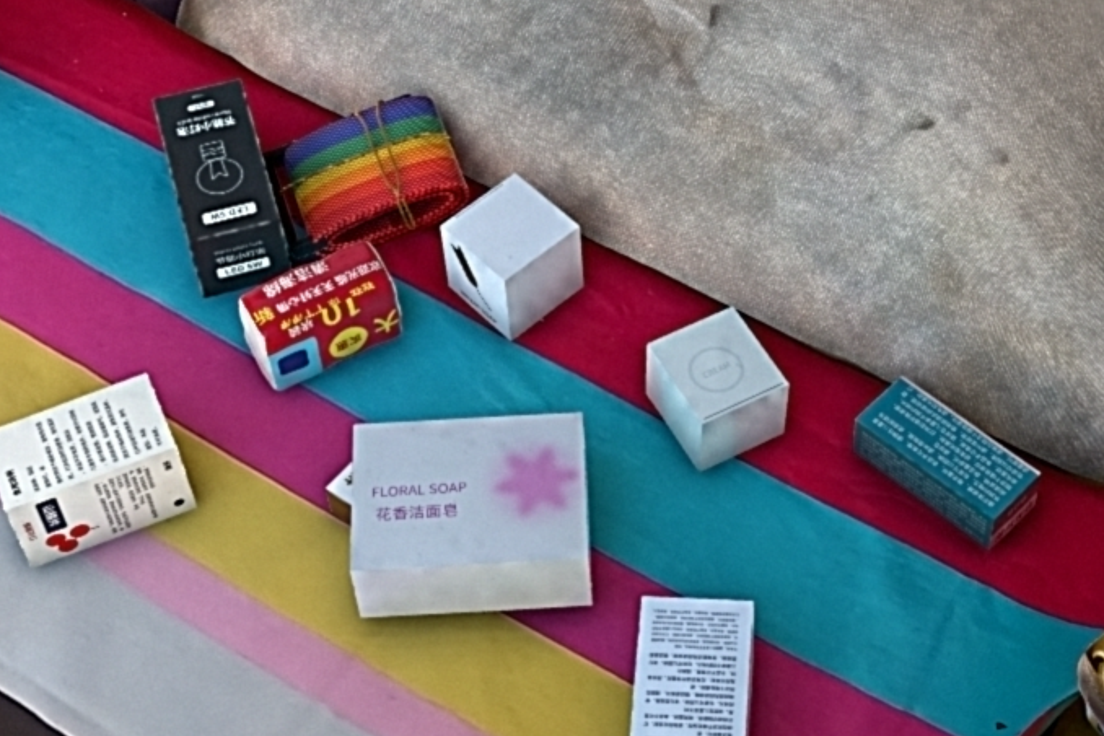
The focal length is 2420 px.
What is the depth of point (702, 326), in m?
0.960
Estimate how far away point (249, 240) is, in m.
0.996
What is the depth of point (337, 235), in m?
1.016
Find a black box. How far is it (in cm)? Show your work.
Position in the image: (215, 147)
Edges: (198, 88), (248, 288)
Apparent size = √((248 − 198)² + (288 − 88)²) = 206 px
Actual size ≈ 9.1 cm
Depth = focal length × actual size / apparent size = 2420 × 9.1 / 206 = 106.9 cm
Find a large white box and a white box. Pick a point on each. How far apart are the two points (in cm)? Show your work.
Large white box: pixel (526, 482), depth ≈ 90.1 cm
White box: pixel (82, 474), depth ≈ 91.6 cm
Gap across the image ≈ 16.9 cm
Depth gap = 91.6 − 90.1 = 1.5 cm
Total distance = √(gap across the image² + depth gap²) = √(16.9² + 1.5²) = 17.0 cm
